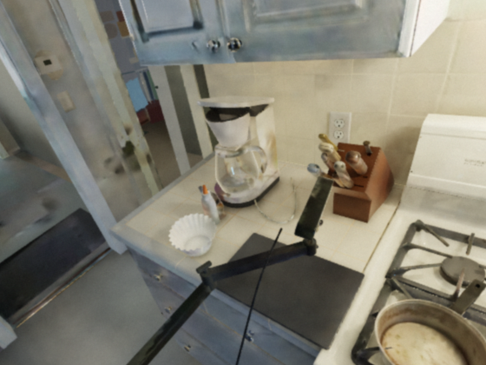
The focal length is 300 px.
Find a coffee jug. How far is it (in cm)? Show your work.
Position in the image: (245, 176)
Edges: (215, 173), (267, 162)
Apparent size = √((267 − 215)² + (173 − 162)²) = 53 px
True size ≈ 17.2 cm
Distance = focal length × true size / apparent size = 300 × 17.2 / 53 = 97.4 cm
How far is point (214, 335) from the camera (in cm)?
101.4
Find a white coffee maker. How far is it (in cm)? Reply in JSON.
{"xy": [248, 124], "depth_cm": 89.1}
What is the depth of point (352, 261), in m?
0.750
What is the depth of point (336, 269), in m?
0.727
